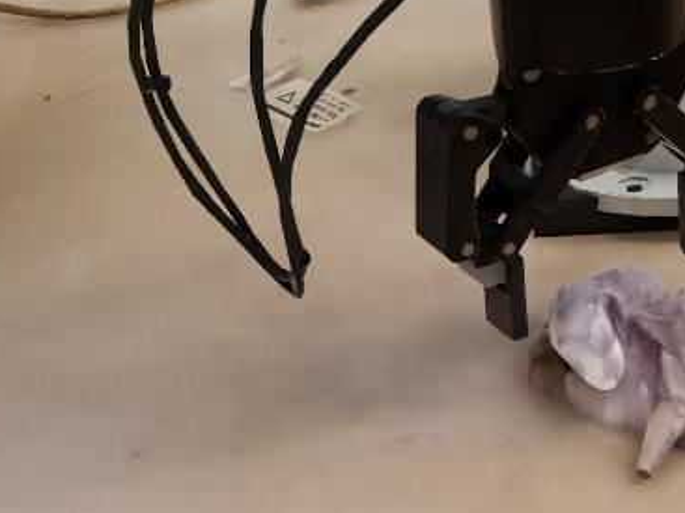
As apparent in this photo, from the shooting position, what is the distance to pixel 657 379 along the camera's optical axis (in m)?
0.832

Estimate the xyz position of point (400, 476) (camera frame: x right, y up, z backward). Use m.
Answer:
(0.022, -0.084, -0.827)

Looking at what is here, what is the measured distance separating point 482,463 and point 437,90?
34.1 centimetres

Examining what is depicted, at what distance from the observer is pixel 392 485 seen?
2.697ft

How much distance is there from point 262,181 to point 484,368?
0.211 meters

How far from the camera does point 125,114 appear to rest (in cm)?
114.1

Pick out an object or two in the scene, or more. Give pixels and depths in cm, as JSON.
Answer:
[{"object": "crumpled rag", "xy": [669, 349], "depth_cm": 84.5}]

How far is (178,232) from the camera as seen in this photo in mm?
1020

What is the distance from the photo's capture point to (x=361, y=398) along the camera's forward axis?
878 mm

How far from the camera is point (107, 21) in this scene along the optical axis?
125.7 centimetres

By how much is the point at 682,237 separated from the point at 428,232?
12.8 centimetres

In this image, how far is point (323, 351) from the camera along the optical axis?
0.912 metres

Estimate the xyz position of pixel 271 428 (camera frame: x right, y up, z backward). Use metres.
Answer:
(-0.028, -0.069, -0.865)

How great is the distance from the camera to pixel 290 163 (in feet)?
2.713

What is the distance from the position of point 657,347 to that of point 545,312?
0.092m
